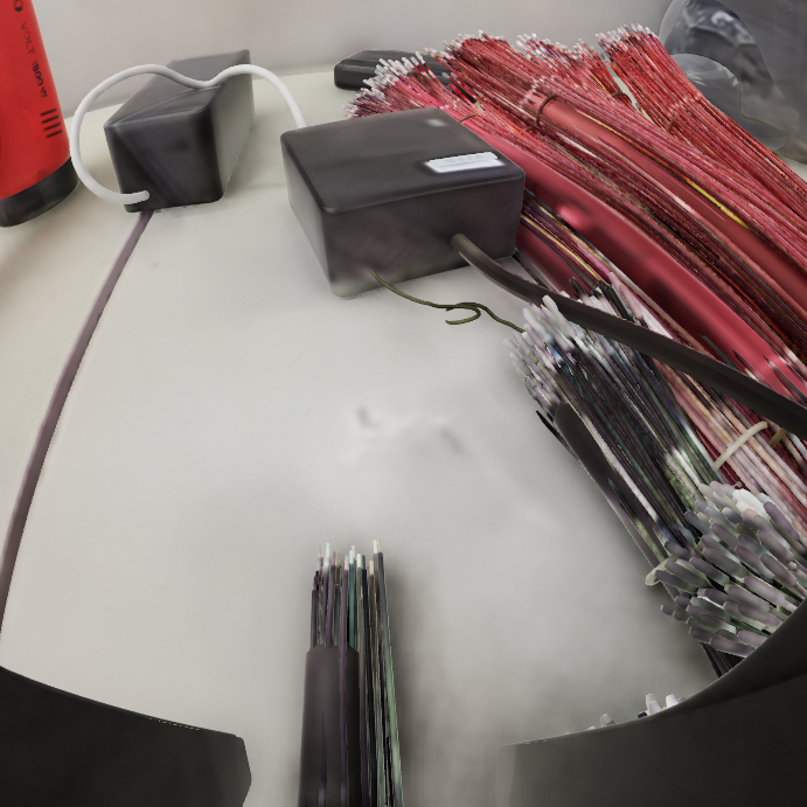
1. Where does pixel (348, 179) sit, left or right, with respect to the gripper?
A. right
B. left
B. left
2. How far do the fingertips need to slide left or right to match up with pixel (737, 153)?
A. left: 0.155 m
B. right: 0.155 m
B. right: 0.155 m
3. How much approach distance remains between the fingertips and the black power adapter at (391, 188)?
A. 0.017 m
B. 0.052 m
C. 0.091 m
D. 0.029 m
C. 0.091 m
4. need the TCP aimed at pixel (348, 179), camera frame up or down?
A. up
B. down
A. up
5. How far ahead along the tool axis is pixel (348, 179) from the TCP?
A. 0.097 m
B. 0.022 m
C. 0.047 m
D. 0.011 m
A. 0.097 m
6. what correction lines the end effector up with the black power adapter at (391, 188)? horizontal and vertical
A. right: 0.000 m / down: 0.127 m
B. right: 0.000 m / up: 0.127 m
B. right: 0.000 m / up: 0.127 m
